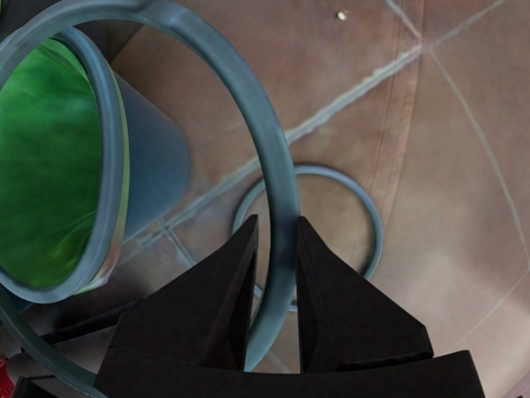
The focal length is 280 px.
Prompt: Is the loose grey bucket ring at column 366, row 274 leftward or rightward of the gripper?
(A) right
(B) left
Response: A

Prompt: Based on the wrist camera, what up or down move of the end effector aligns it with the loose grey bucket ring at column 366, row 274?
(A) up 12.0 inches
(B) down 12.0 inches
Response: B

Prompt: Question for the scene: gripper goes 20 inches ahead in its facing direction — is the loose grey bucket ring at column 366, row 274 still beyond it?
(A) No
(B) Yes
Response: A

